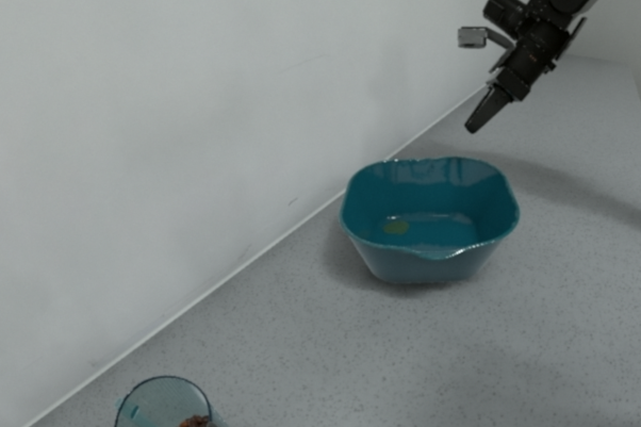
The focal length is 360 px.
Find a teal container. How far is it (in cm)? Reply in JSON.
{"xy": [398, 220], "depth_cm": 55.2}
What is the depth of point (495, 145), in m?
0.76
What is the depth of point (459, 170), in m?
0.53
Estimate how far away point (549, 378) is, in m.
0.29
